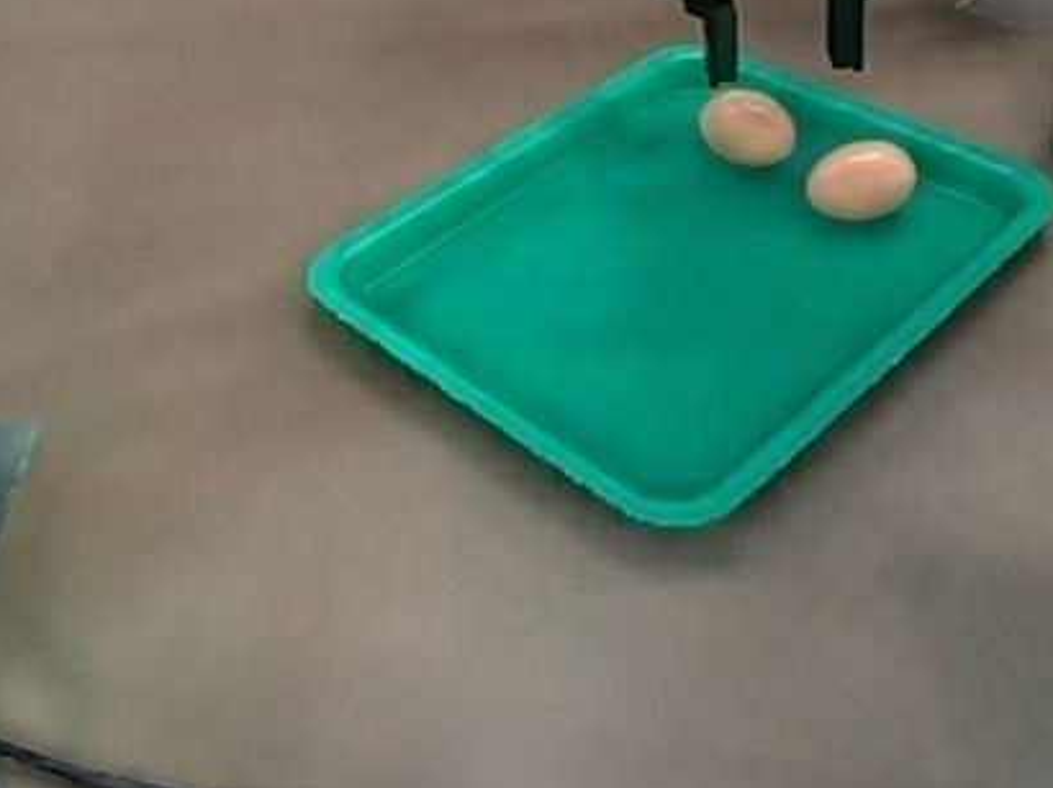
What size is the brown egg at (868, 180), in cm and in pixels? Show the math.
True size ≈ 5.5 cm
Endpoints: (806, 180), (913, 180)
Size in the image = 913 - 806 = 107 px
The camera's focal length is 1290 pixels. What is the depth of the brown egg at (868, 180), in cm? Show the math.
Depth = focal length * true size / size in the image = 1290 * 5.5 / 107 = 66.3 cm
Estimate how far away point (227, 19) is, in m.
0.957
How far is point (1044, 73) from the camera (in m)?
0.820
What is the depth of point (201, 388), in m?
0.645
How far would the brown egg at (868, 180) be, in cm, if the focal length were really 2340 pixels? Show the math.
Depth = focal length * true size / size in the image = 2340 * 5.5 / 107 = 120.3 cm
